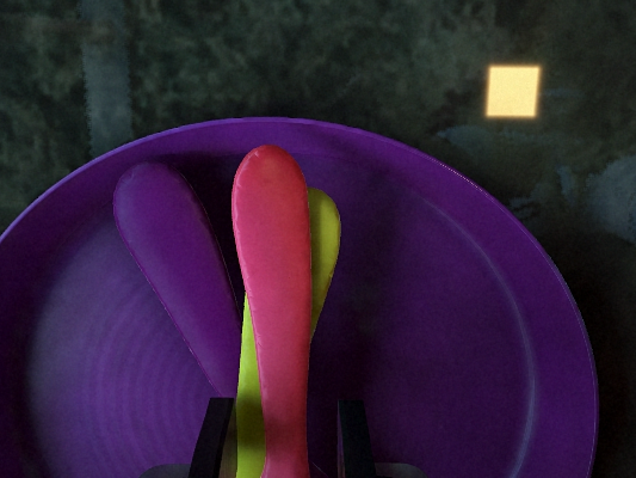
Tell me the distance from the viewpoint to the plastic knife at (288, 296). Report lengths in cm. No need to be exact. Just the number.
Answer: 17
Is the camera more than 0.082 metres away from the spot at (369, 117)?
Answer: Yes
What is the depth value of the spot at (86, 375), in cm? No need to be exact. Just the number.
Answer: 21
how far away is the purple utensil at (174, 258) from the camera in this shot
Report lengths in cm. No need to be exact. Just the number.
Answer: 18
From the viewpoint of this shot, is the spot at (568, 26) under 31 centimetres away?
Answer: Yes
